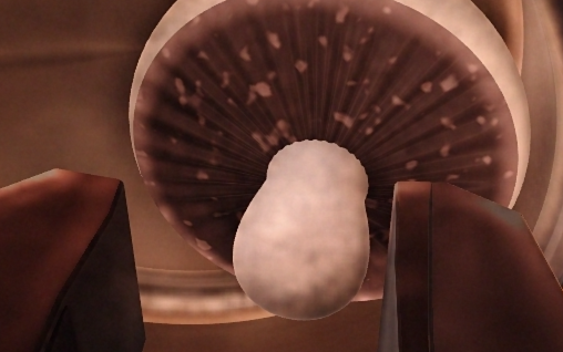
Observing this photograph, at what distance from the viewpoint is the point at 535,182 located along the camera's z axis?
0.340ft

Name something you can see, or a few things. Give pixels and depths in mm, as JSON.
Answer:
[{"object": "toy mushroom", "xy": [292, 138], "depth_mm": 97}]

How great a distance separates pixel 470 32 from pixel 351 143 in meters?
0.017

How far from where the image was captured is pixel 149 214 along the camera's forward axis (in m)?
0.136

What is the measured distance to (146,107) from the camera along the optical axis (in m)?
0.101

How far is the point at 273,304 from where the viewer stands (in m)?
0.088

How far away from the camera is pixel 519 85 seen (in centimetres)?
9.6

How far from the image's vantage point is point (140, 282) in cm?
14.4

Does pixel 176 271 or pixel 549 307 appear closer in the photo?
pixel 549 307

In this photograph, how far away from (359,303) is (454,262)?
0.210 ft

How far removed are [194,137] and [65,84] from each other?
3.1 centimetres

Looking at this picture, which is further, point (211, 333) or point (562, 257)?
point (211, 333)

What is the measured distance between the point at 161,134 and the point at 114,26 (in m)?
0.022

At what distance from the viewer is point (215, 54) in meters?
0.095

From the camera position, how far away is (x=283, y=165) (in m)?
0.094

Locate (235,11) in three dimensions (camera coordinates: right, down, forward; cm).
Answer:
(-0.5, -1.7, 9.2)

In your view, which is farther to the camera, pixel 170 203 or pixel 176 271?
pixel 176 271

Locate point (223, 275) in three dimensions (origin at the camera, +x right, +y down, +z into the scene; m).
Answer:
(-0.009, 0.015, 0.143)
